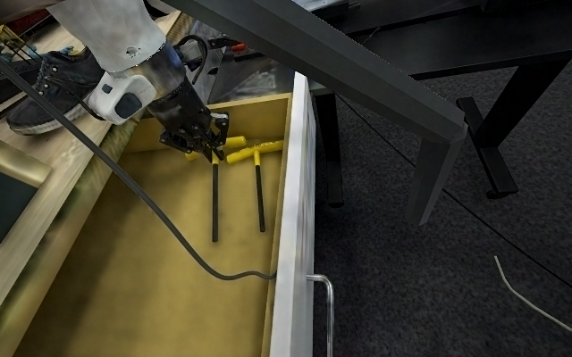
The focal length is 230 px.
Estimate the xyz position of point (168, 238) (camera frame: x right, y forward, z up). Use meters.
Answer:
(-0.221, 0.440, -0.113)

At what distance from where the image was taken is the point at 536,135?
3.541 ft

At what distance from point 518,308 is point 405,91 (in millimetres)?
1087

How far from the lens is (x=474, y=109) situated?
1.107 meters

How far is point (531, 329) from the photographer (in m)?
0.766

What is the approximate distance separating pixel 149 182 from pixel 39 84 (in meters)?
0.240

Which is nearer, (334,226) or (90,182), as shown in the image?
(90,182)

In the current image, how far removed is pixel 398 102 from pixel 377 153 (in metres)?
1.159

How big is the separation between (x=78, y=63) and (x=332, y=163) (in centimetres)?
95.7

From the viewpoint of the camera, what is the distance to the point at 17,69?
55.7 centimetres

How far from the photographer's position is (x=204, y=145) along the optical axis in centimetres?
45.6

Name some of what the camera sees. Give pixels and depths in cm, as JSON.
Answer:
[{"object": "yellow handle hex key", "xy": [215, 220], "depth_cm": 40.8}]

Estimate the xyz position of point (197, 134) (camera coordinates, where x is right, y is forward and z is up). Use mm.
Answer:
(-152, 403, 76)

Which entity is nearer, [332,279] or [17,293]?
[17,293]

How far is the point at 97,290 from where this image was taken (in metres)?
0.419

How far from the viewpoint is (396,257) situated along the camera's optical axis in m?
0.968

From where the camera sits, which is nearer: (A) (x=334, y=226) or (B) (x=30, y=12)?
(B) (x=30, y=12)

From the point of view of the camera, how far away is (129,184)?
152 mm
